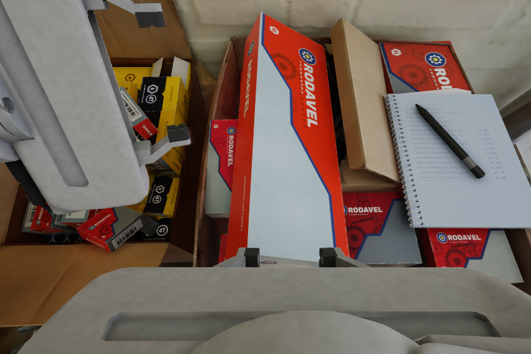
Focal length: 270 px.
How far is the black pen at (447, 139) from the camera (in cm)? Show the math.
Actual size ~ 13.2 cm
Endpoints: (415, 104), (482, 177)
Size in pixels = sqrt((482 - 415)**2 + (177 - 104)**2) = 99 px
Distance from the camera = focal length * actual size / size in pixels = 270 * 13.2 / 99 = 36.0 cm
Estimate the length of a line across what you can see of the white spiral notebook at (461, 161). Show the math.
Actual size ~ 16.9 cm
Endpoints: (400, 173), (516, 151)
Size in pixels = sqrt((516 - 400)**2 + (173 - 151)**2) = 118 px
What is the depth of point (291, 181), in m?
0.298
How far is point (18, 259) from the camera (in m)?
0.346
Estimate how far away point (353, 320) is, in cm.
6.3
